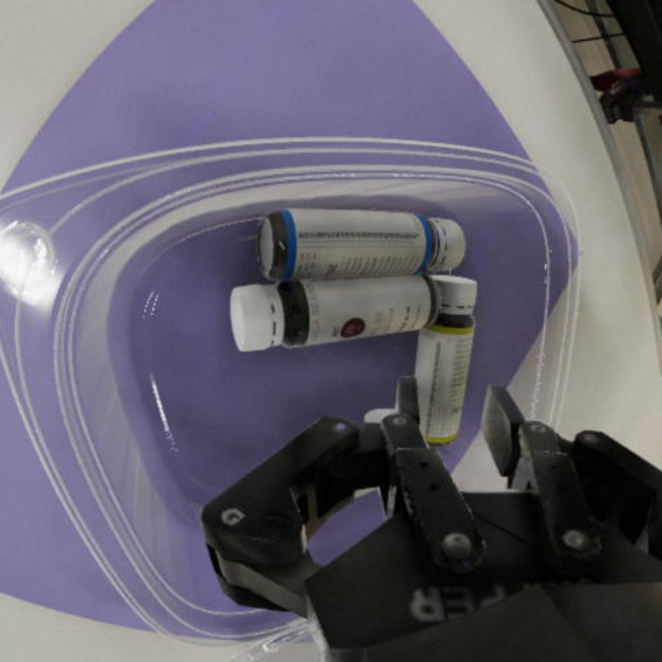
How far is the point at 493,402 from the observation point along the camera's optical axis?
14.6cm

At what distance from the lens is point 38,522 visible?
0.419 ft

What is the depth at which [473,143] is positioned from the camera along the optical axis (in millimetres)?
171

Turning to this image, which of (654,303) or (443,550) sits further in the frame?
(654,303)

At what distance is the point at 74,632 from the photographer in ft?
0.475

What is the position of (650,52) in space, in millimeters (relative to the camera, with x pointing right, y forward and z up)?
(231, 190, 225)

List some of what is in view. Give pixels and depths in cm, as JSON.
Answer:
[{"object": "white-labeled bottle", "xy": [417, 293], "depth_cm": 14.9}]

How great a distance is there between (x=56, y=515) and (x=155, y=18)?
189mm

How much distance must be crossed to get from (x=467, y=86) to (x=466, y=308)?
107mm

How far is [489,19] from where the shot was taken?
0.512 ft

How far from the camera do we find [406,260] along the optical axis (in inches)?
5.62

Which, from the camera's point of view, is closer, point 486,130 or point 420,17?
point 420,17

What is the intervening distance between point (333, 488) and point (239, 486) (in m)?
0.040

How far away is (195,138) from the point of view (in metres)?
0.124

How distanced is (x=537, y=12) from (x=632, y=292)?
244 mm

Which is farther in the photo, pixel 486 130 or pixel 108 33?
pixel 486 130

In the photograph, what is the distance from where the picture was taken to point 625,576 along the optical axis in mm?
57

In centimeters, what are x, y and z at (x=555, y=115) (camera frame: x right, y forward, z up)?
(12.6, 19.1, 13.2)
